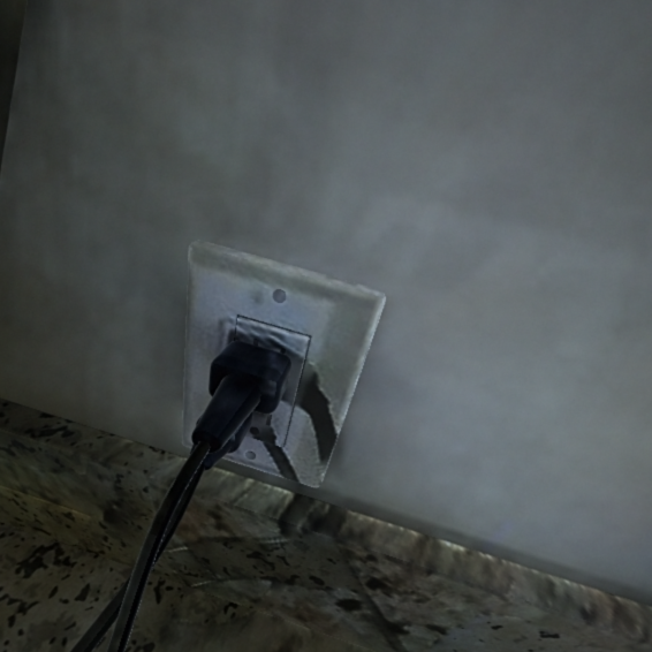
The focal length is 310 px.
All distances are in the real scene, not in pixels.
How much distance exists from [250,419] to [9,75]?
0.146m

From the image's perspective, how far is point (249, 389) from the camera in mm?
113

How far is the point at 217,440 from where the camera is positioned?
0.306 feet

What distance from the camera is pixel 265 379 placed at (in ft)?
0.385

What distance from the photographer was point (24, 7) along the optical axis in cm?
9.4

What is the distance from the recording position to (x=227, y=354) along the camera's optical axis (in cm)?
12.2

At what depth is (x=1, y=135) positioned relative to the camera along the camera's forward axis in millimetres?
93

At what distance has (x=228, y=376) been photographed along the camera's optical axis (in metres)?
0.116

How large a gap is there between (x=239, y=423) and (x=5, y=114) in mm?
122

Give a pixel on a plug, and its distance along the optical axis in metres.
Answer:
(251, 374), 0.117 metres

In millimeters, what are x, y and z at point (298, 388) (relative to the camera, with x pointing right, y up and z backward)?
(-21, -31, -147)

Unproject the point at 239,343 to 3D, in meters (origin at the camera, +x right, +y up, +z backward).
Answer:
(-0.045, -0.009, -0.131)

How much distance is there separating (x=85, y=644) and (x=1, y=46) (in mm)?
173

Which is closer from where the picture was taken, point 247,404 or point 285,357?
point 247,404

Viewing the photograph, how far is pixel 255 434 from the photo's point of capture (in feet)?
0.522
